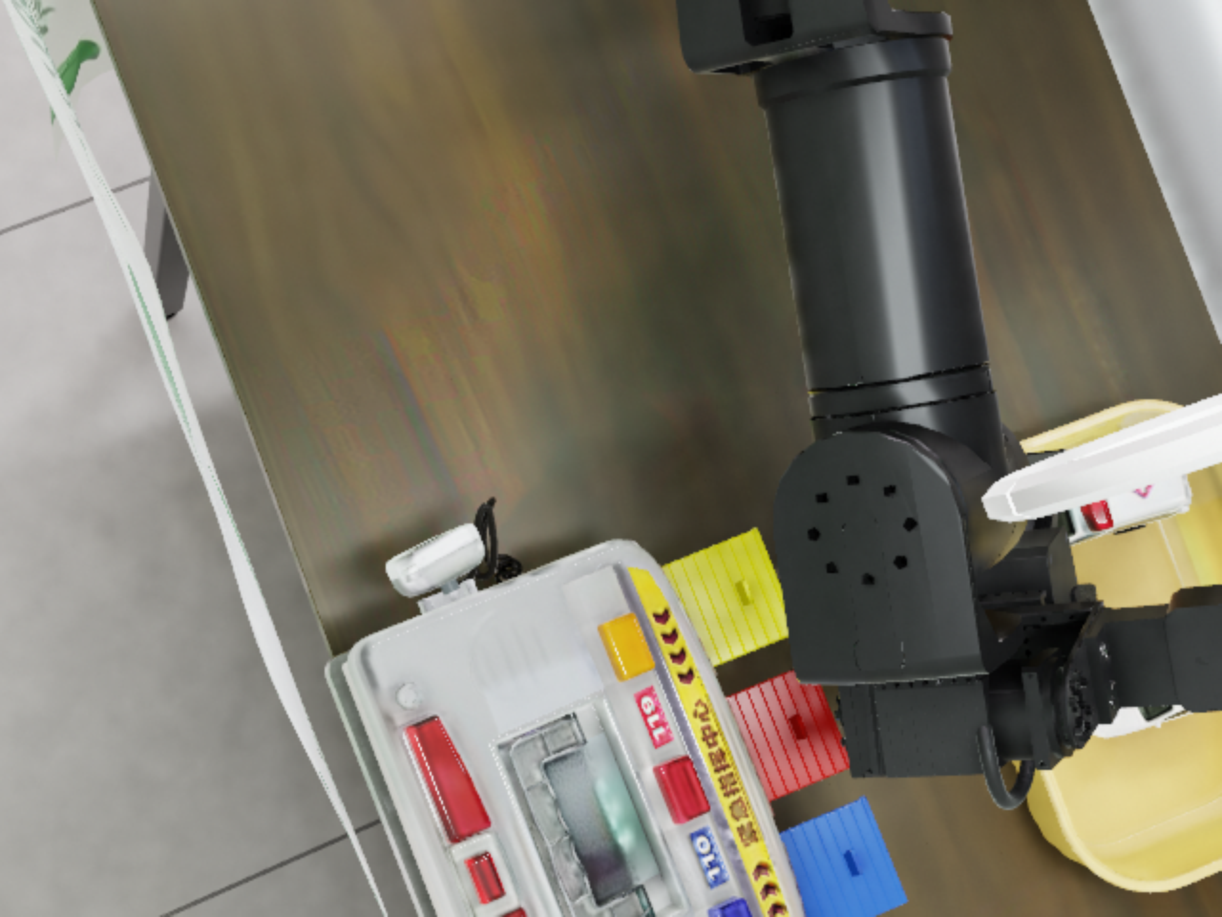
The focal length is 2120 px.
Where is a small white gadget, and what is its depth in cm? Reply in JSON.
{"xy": [449, 549], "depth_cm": 99.2}
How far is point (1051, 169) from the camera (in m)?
1.222
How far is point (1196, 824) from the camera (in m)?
1.178
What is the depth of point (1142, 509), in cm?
114.8
